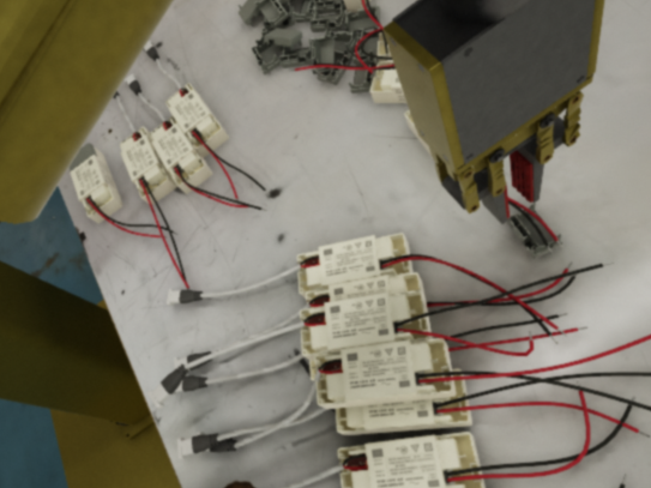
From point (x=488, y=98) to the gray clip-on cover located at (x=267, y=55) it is 0.449 m.
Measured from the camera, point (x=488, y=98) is 0.279 m away.
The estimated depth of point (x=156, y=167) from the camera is 0.623 m.
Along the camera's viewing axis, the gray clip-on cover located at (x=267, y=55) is 0.669 m out.
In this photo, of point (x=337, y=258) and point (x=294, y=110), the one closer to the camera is point (x=337, y=258).
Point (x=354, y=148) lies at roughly 0.576 m from the camera.
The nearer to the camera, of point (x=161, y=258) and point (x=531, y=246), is point (x=531, y=246).
